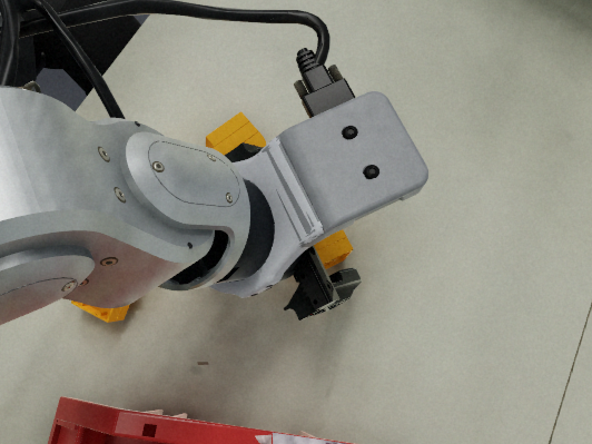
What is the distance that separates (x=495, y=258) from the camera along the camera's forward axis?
1.229 ft

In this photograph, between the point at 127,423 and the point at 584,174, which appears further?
the point at 584,174

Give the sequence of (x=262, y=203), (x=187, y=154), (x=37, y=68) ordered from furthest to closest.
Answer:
(x=37, y=68) → (x=262, y=203) → (x=187, y=154)

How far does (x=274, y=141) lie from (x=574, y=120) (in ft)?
1.003

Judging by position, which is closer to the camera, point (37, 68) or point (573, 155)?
point (573, 155)

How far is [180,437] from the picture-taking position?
24.4 centimetres

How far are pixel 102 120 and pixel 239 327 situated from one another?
0.199m

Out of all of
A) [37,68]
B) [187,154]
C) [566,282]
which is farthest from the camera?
[37,68]

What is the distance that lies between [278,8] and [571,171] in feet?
0.869

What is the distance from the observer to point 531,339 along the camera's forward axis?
1.174 feet

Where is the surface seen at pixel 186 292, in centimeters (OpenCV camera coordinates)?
(-7.3, 4.7, 34.2)

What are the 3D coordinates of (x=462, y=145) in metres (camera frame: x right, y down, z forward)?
(0.128, -0.059, 0.402)

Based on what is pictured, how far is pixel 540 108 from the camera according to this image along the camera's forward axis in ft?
1.382

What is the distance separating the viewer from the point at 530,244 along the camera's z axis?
1.251ft

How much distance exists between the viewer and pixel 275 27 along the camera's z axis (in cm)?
41.9

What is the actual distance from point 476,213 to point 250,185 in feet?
0.708

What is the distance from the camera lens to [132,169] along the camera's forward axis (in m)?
0.159

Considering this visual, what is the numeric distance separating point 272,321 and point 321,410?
64mm

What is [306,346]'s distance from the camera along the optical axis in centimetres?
34.0

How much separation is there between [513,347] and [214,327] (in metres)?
0.203

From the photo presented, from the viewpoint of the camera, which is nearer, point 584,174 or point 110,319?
point 110,319

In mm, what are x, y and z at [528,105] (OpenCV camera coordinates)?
(186, -94, 421)

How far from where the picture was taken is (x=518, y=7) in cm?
45.3
